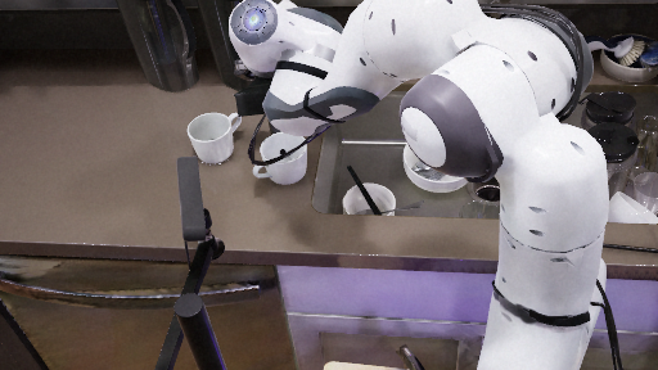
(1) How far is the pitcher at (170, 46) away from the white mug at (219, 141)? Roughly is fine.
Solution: 1 ft.
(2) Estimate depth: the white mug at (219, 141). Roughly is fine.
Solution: 5 ft.
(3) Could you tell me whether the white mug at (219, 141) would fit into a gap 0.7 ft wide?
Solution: Yes.
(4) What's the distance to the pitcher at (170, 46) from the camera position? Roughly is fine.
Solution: 5 ft.
